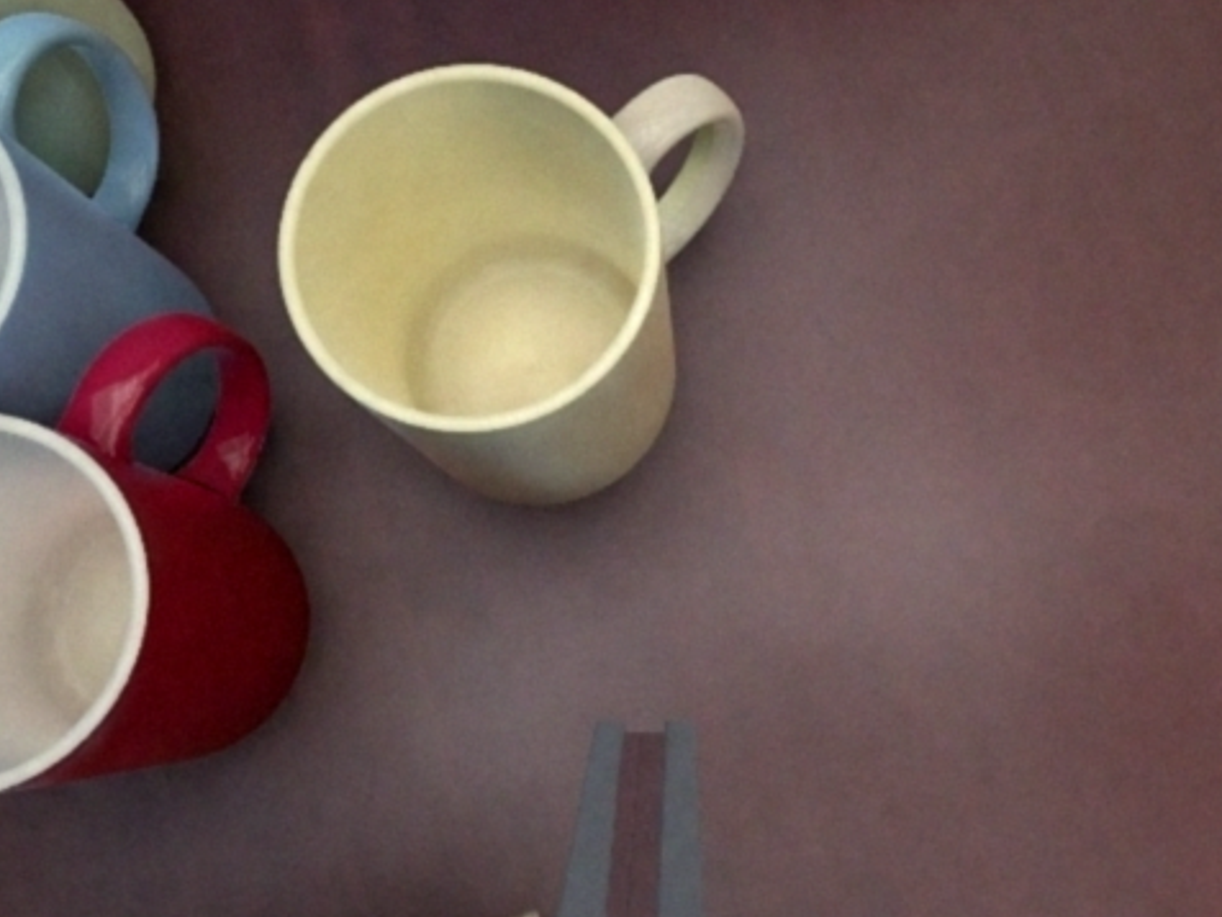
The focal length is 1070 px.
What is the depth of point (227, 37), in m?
0.34
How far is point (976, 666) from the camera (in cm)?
31.2
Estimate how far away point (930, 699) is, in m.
0.31
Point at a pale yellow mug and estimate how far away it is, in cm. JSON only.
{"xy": [499, 222], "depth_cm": 30.0}
